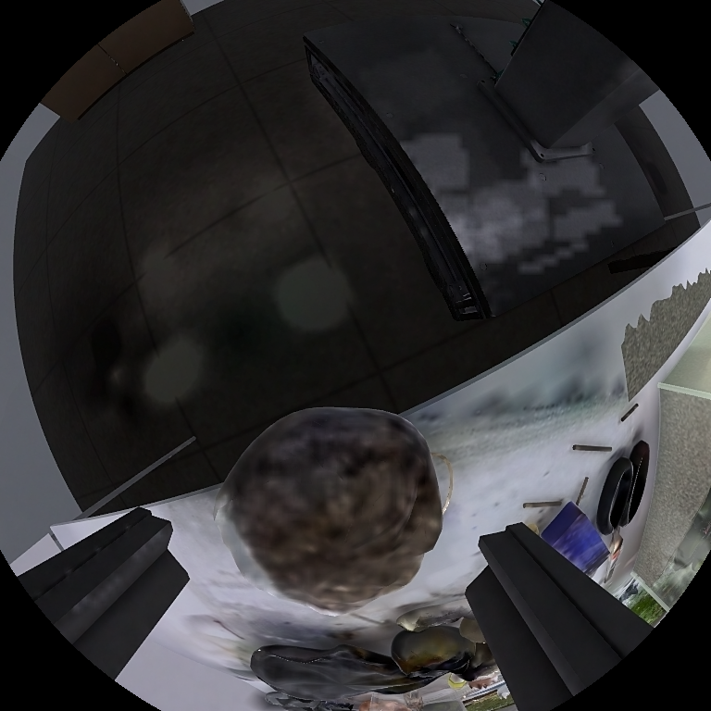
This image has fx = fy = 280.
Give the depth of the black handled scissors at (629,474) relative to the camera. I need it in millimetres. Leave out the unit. 100
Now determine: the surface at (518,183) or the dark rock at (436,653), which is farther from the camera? surface at (518,183)
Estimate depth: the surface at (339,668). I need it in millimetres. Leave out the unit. 105
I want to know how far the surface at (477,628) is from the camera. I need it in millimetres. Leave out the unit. 94
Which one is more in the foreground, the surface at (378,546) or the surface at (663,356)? surface at (378,546)
